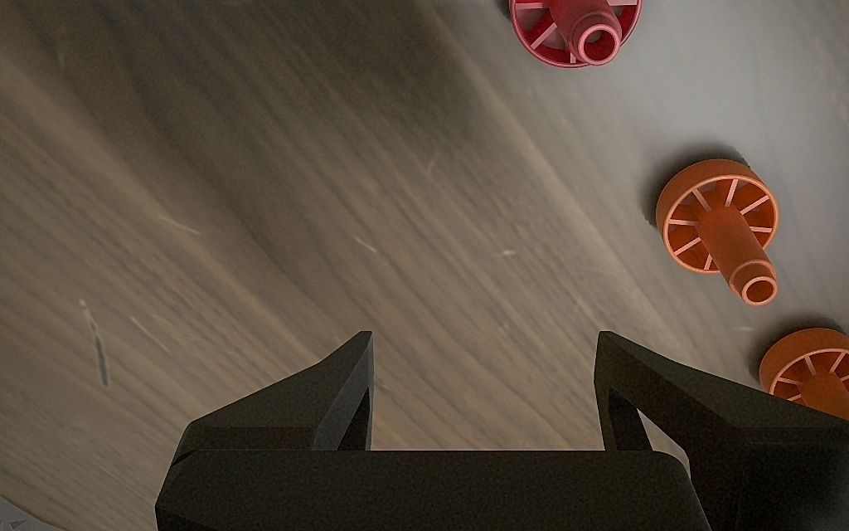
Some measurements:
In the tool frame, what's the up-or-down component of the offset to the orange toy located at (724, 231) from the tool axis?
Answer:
0.4 inches up
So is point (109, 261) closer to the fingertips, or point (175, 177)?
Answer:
point (175, 177)
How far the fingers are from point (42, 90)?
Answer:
6.0 inches
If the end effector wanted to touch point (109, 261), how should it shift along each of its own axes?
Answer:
4.7 inches left, 0.7 inches down, 3.2 inches forward
